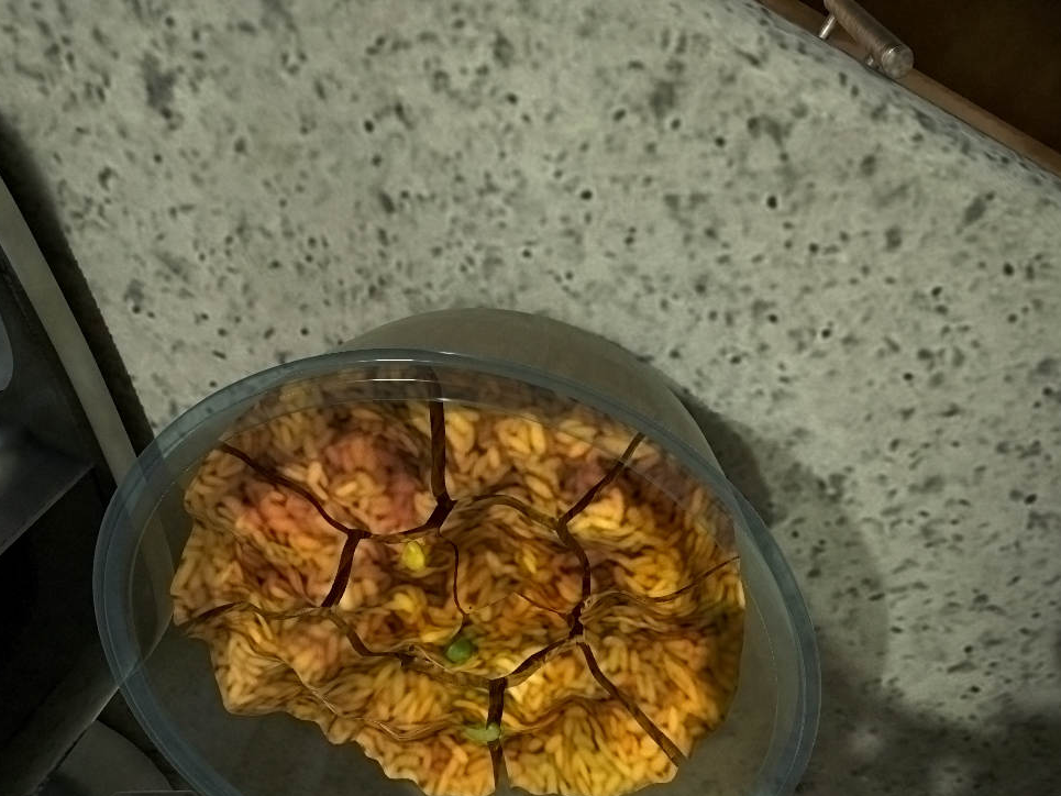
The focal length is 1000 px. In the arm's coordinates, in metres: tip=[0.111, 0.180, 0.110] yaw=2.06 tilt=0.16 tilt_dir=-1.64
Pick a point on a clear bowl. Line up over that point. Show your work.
Clear bowl: at (494, 369)
Where the gripper would land: (654, 243)
Error right in the picture: about -0.026 m
Error up in the picture: about 0.000 m
Picture right, in the arm's axes = (cos(yaw), sin(yaw)) = (cos(2.06), sin(2.06)) = (-0.470, 0.883)
Picture up, in the arm's axes = (-sin(yaw), cos(yaw)) = (-0.883, -0.470)
Move = error right * picture right + error up * picture up = -0.026 * (-0.470, 0.883) + 0.000 * (-0.883, -0.470) = (0.012, -0.023) m
Target = tip + move = (0.111, 0.180) + (0.012, -0.023) = (0.123, 0.157) m
Distance to move = sqrt(0.012^2 + (-0.023)^2) = 0.026 m
Already lined up (within 0.02 m)? 0.026 >= 0.02, so no
